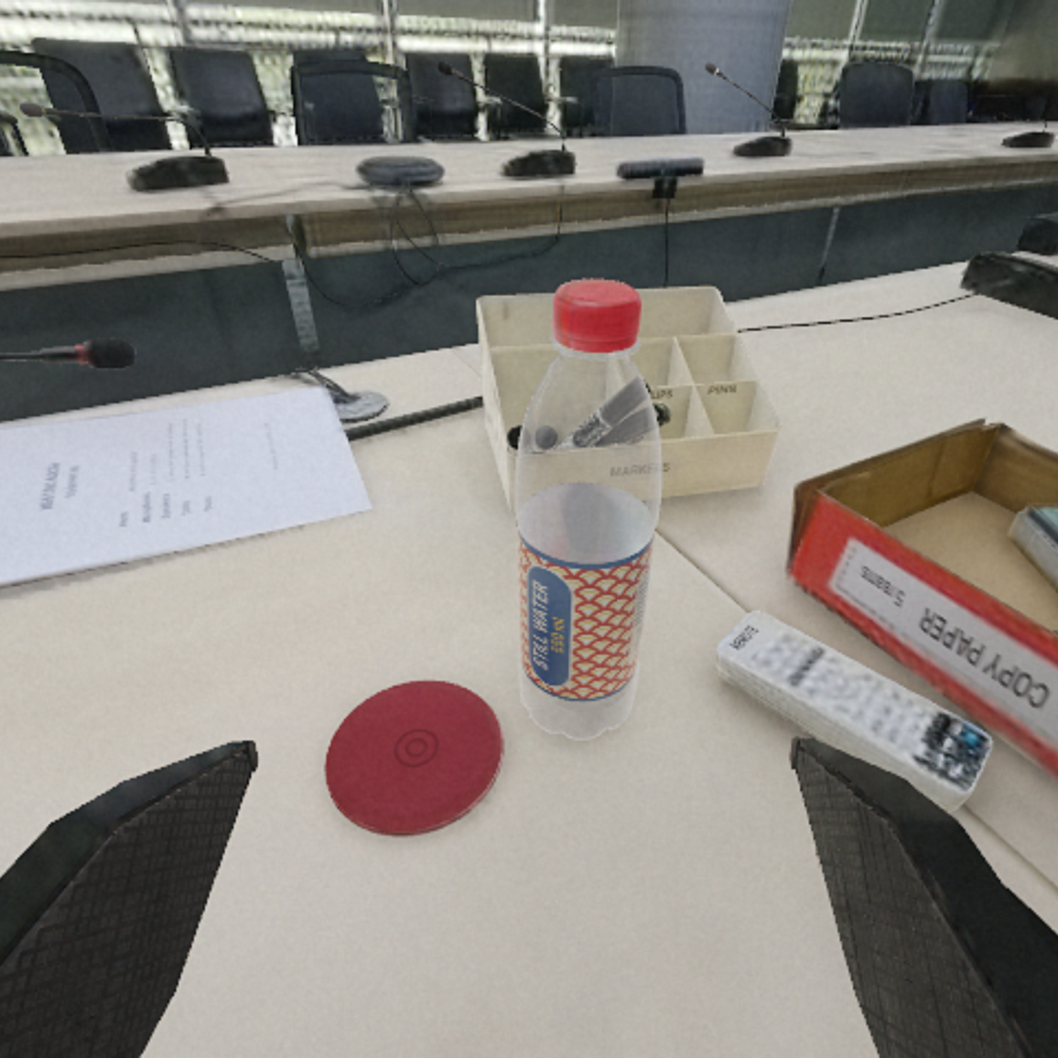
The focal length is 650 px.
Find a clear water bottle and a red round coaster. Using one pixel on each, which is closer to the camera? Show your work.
Clear water bottle: at (567, 646), depth ≈ 29.9 cm
Red round coaster: at (455, 750), depth ≈ 33.2 cm
Comparison: 29.9 < 33.2
Closer to the camera: clear water bottle
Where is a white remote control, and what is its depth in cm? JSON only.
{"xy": [838, 686], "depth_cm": 34.7}
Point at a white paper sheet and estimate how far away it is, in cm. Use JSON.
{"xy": [294, 461], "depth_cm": 53.8}
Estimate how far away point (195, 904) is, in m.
0.085
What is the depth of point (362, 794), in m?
0.311
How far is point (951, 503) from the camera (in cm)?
52.8
